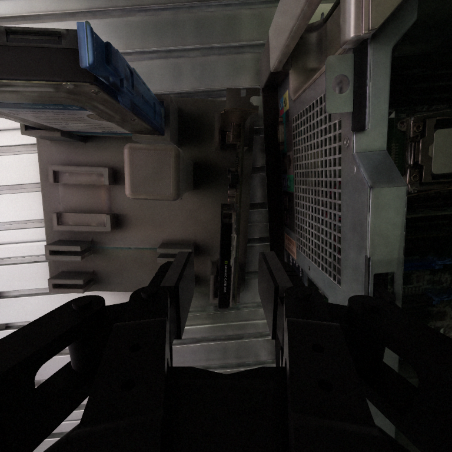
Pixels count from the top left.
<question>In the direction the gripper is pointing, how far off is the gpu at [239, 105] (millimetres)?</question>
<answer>approx. 45 millimetres</answer>
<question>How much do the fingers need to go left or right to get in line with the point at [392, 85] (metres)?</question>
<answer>right: 0.158 metres</answer>
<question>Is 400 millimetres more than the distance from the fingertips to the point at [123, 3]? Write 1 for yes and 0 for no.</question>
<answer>1</answer>
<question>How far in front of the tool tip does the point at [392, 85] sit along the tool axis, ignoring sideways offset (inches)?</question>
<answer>approx. 6.2 inches</answer>
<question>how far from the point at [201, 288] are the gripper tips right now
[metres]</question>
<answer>approx. 0.181 metres</answer>
